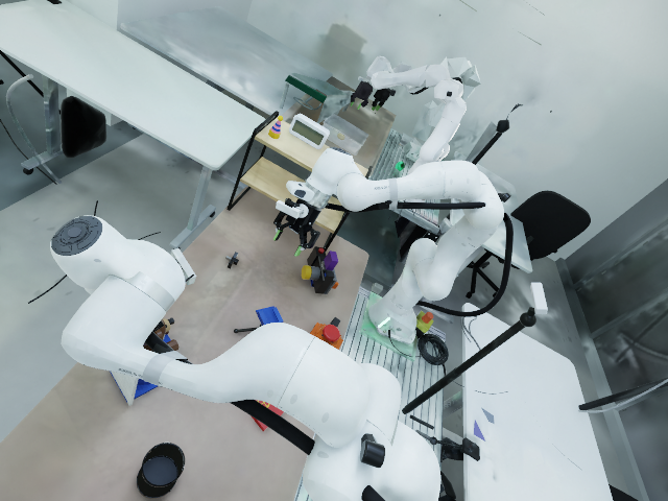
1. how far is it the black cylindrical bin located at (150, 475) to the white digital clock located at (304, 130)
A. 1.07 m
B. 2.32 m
A.
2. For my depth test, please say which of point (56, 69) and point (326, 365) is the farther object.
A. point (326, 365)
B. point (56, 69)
B.
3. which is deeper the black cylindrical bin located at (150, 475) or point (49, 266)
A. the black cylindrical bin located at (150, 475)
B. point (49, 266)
B.
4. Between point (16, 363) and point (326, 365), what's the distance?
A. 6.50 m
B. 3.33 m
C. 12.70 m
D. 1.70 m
D.
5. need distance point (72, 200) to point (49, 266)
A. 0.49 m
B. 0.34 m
A.
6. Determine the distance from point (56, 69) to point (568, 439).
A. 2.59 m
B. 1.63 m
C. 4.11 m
A.
